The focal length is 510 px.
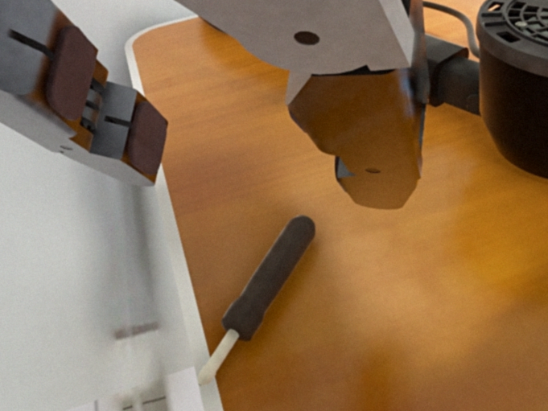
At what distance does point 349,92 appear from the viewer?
11.6 cm

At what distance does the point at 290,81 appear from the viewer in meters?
0.132

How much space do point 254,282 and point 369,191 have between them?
0.090 metres

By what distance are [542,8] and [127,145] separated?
246 mm

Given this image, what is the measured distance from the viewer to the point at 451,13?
1.425 feet

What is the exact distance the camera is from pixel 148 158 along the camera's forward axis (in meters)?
0.235

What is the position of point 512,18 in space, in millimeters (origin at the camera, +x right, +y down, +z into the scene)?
(134, -105, 291)

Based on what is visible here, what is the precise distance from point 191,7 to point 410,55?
0.141 ft

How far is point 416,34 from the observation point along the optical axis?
0.411ft

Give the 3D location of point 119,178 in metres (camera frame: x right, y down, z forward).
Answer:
(-0.076, -0.014, 0.251)

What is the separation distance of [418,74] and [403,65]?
0.041 meters

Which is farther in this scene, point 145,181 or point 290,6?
point 145,181

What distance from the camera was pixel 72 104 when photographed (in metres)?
0.174

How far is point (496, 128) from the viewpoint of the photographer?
30.7 centimetres

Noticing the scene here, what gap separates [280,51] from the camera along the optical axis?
4.05 inches

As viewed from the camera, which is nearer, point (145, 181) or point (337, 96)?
point (337, 96)

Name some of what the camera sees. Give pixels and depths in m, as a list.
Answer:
- black handled screwdriver [250, 300]: 0.254 m

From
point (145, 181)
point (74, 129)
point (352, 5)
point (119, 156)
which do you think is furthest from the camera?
point (145, 181)
